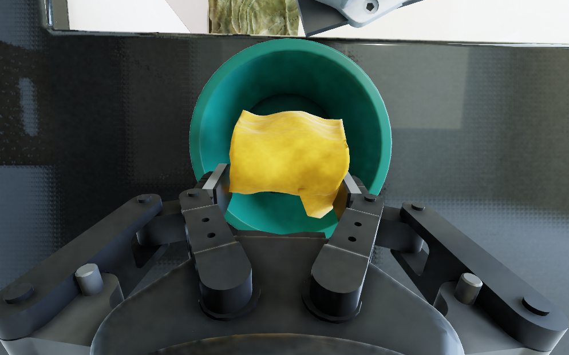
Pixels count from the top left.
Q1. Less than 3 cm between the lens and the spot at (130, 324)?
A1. No

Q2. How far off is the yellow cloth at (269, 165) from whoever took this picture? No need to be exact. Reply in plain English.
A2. The yellow cloth at (269, 165) sits 12 cm from the camera.

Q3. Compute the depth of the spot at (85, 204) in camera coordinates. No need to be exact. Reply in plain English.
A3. The camera sees the spot at (85, 204) at a depth of 31 cm.

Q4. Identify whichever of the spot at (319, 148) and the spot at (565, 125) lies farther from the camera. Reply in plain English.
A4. Seen from the camera, of the spot at (319, 148) and the spot at (565, 125) the further one is the spot at (565, 125).

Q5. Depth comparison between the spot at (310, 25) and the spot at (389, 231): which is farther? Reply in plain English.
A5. Looking at the spot at (310, 25) and the spot at (389, 231), the one further back is the spot at (310, 25).

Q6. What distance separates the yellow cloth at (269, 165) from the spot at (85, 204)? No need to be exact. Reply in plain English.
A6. The direct distance between the yellow cloth at (269, 165) and the spot at (85, 204) works out to 31 cm.

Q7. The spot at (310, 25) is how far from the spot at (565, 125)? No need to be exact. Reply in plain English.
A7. The spot at (565, 125) and the spot at (310, 25) sit about 33 cm from each other.

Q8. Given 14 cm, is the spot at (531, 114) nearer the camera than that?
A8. No

